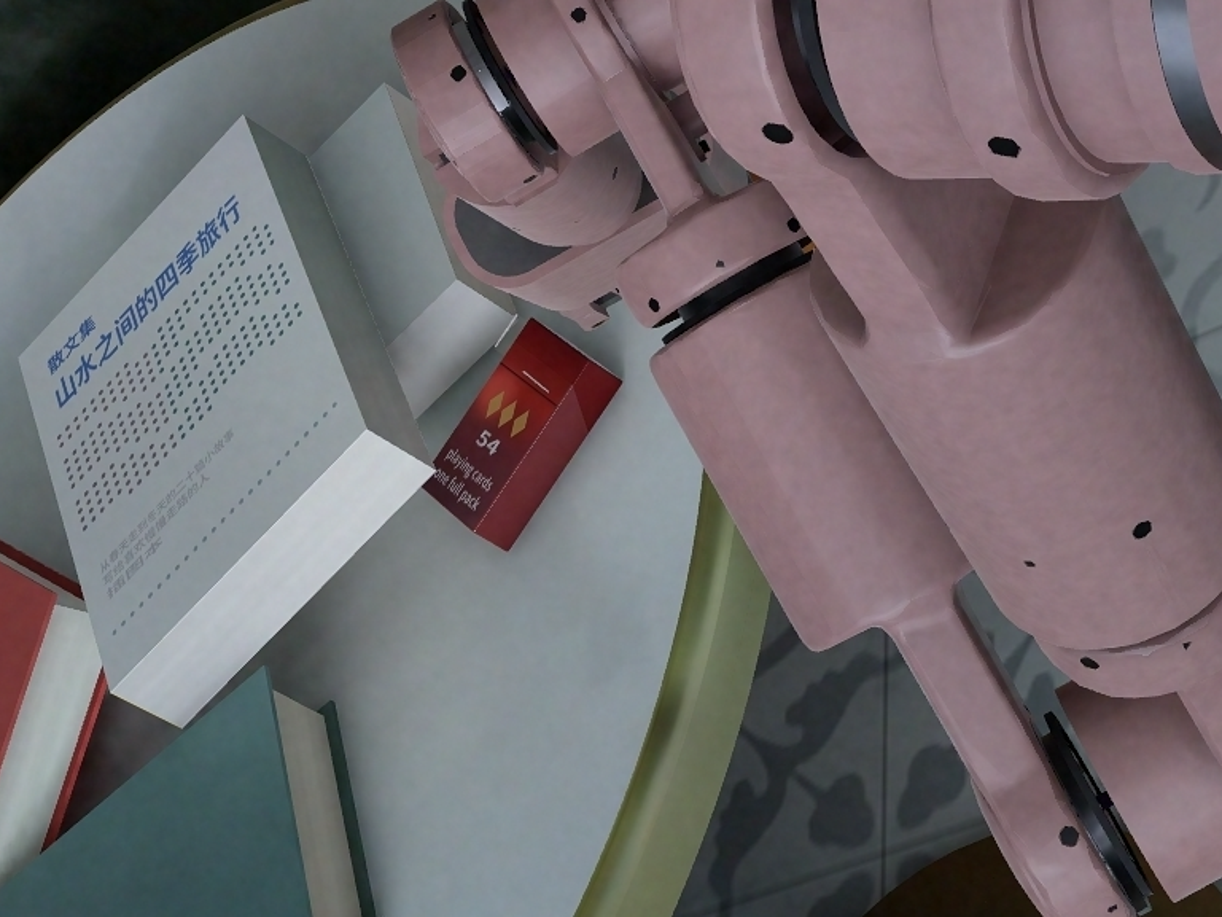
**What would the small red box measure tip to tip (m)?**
about 0.09 m

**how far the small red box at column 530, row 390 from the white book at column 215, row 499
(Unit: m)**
about 0.15 m

